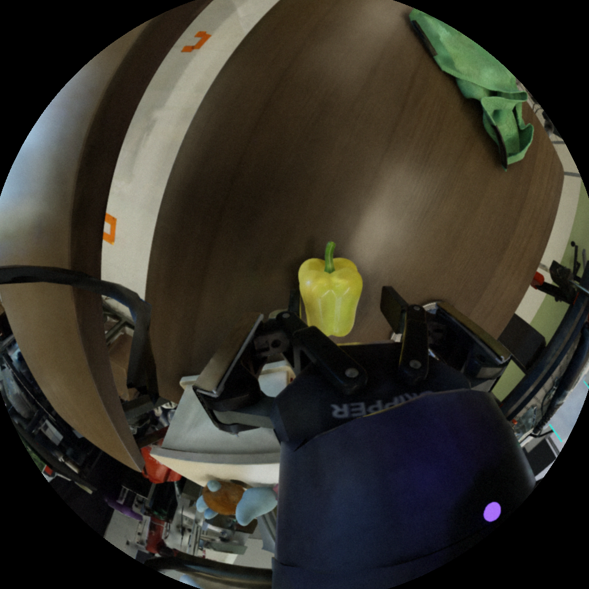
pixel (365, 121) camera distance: 12.1 cm
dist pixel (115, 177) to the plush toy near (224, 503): 128.0 cm
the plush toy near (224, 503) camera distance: 12.3 cm
